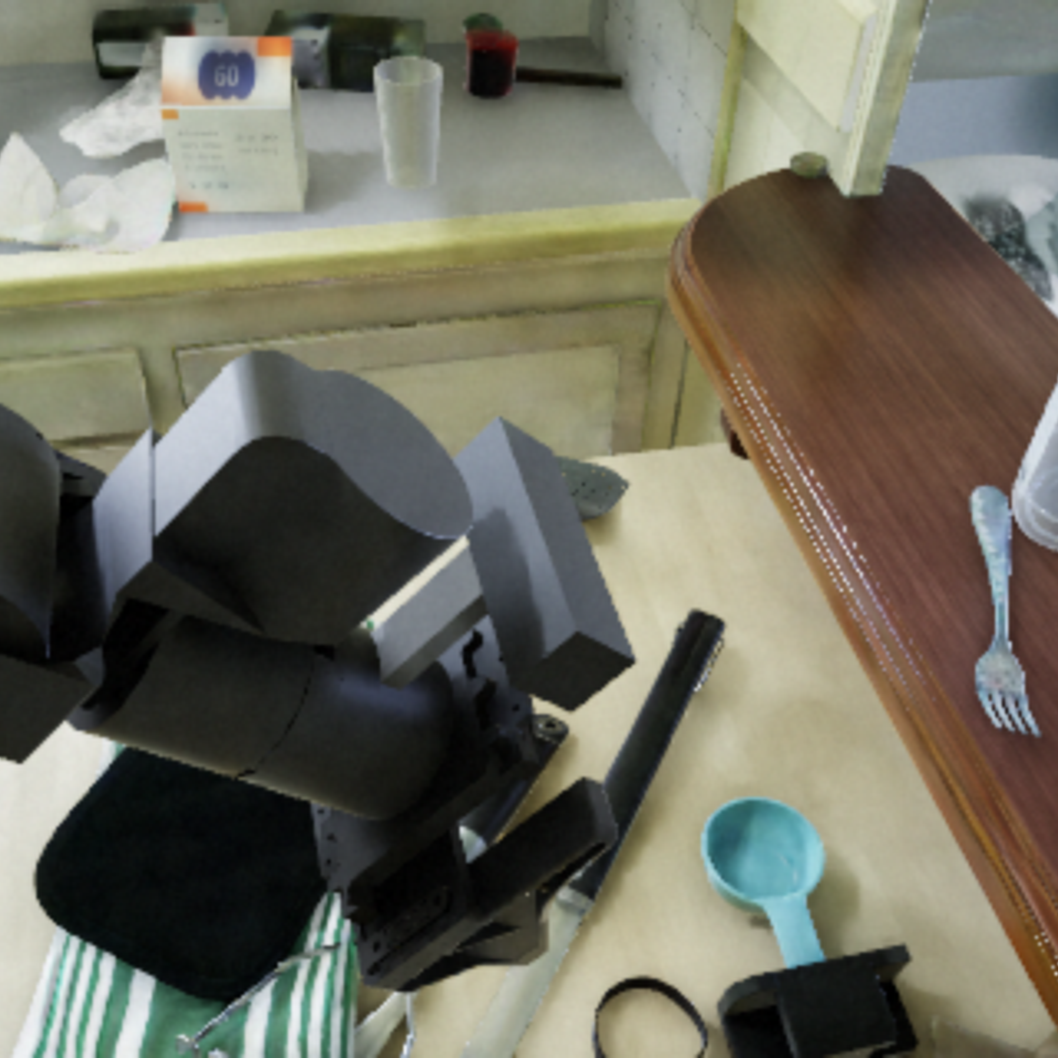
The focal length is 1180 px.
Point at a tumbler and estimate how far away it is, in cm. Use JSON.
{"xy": [401, 107], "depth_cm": 126.2}
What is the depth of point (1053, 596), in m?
0.672
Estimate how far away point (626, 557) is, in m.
0.909
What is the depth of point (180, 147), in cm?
123.1
